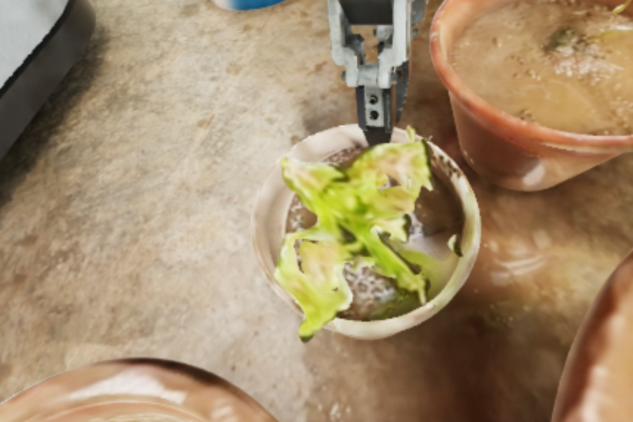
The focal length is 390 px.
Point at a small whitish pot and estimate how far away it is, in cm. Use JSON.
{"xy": [331, 202], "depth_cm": 19.3}
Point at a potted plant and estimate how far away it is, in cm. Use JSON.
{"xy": [632, 53], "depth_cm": 30.2}
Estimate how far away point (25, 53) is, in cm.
43.0
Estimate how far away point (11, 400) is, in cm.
17.9
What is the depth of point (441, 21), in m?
0.309
